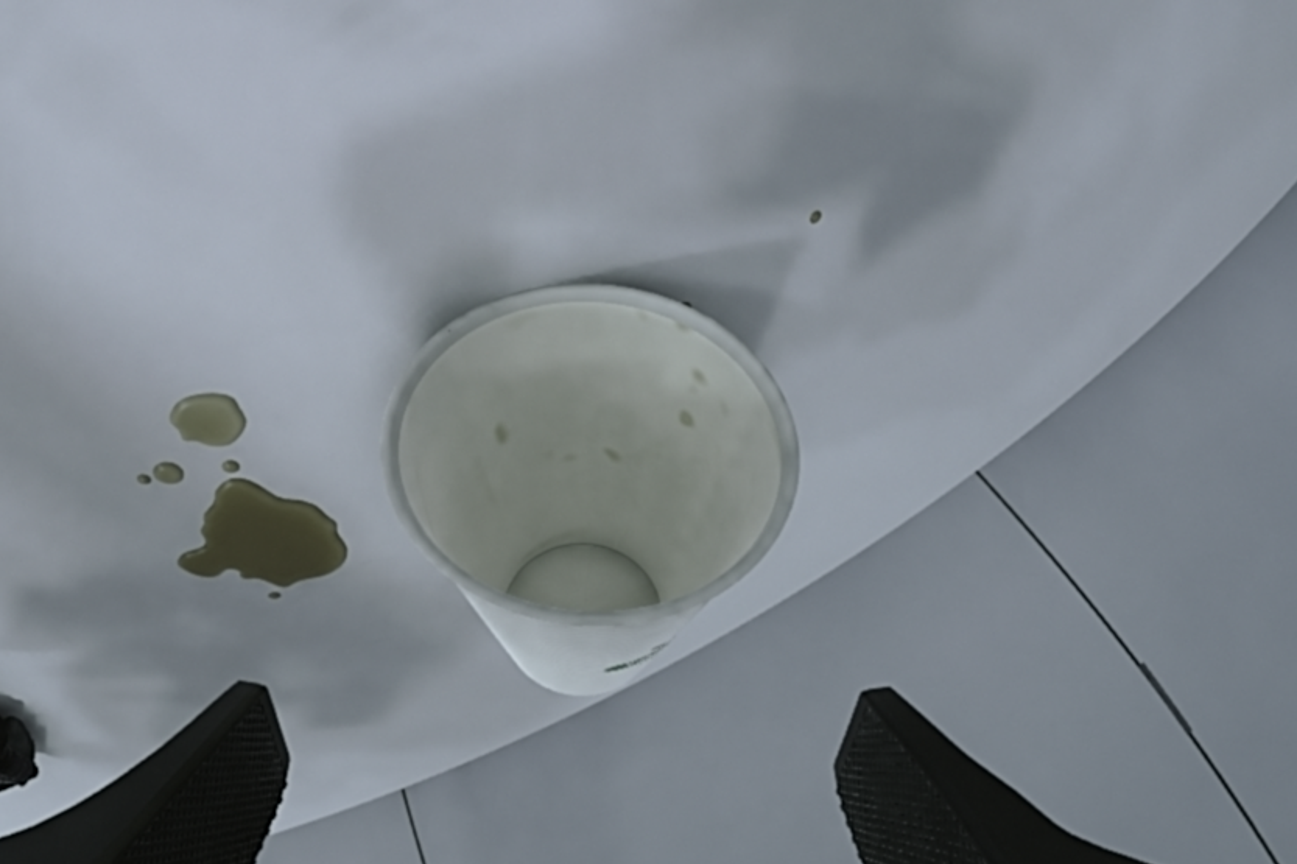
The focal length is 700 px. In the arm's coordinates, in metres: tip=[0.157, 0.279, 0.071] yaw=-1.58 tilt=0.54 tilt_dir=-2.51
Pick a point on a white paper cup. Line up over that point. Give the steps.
White paper cup: pixel (653, 442)
Spot straight below the gripper: (516, 611)
Offset right in the image ≈ 0.054 m
Offset up in the image ≈ -0.030 m (measured in the arm's xy plane; from this camera angle, the point appears above the landing spot)
Image right, in the arm's axes = (cos(yaw), sin(yaw)) = (cos(-1.58), sin(-1.58)) = (-0.009, -1.000)
Image up, in the arm's axes = (-sin(yaw), cos(yaw)) = (1.000, -0.009)
Move = offset right * image right + offset up * image up = 0.054 * (-0.009, -1.000) + (-0.030) * (1.000, -0.009) = (-0.030, -0.054) m
New position = tip + move = (0.157, 0.279) + (-0.030, -0.054) = (0.127, 0.225) m
Length of the move = sqrt((-0.030)^2 + (-0.054)^2) = 0.062 m
Lined up before moving (within 0.02 m)? 0.062 >= 0.02, so no
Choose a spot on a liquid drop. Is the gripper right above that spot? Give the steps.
Liquid drop: pixel (214, 410)
Spot straight below the gripper: (516, 611)
Offset right in the image ≈ -0.060 m
Offset up in the image ≈ 0.006 m
Image right, in the arm's axes = (cos(yaw), sin(yaw)) = (cos(-1.58), sin(-1.58)) = (-0.009, -1.000)
Image up, in the arm's axes = (-sin(yaw), cos(yaw)) = (1.000, -0.009)
Move = offset right * image right + offset up * image up = -0.060 * (-0.009, -1.000) + 0.006 * (1.000, -0.009) = (0.007, 0.060) m
New position = tip + move = (0.157, 0.279) + (0.007, 0.060) = (0.164, 0.339) m
Length of the move = sqrt(0.007^2 + 0.060^2) = 0.060 m
Lined up (within 0.02 m)? 0.060 >= 0.02, so no
